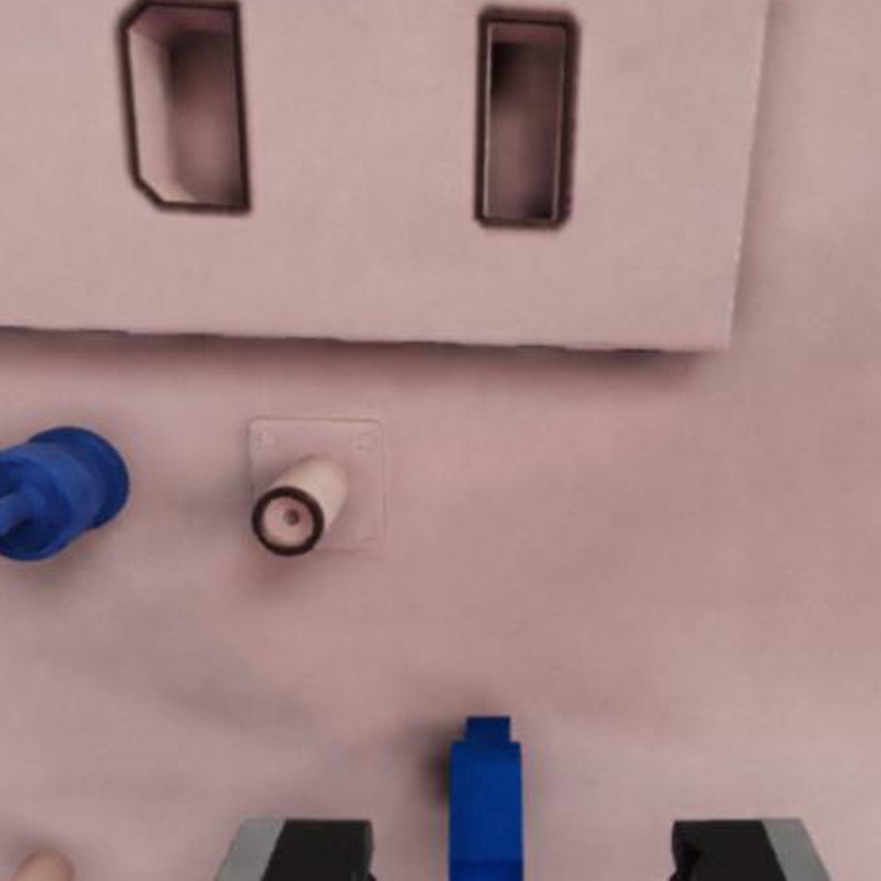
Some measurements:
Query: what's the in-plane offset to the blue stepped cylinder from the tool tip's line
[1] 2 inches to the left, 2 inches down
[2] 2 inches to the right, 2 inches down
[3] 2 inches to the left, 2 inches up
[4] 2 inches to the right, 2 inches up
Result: [3]
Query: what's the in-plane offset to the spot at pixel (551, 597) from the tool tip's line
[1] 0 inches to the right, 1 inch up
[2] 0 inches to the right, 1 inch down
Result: [1]
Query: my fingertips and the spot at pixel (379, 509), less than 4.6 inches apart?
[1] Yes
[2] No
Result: [1]
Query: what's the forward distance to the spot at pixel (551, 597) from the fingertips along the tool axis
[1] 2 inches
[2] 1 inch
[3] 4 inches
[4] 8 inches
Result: [2]
